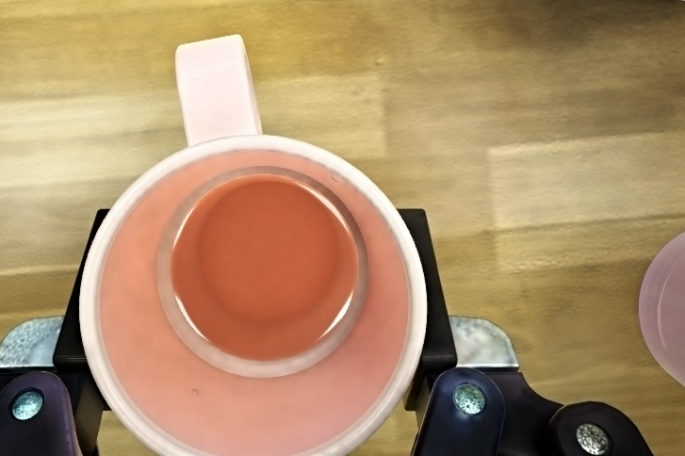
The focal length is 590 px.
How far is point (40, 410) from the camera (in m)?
0.095
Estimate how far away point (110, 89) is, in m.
0.189
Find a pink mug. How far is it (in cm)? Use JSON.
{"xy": [271, 304], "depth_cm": 14.5}
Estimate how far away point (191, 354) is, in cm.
13.8
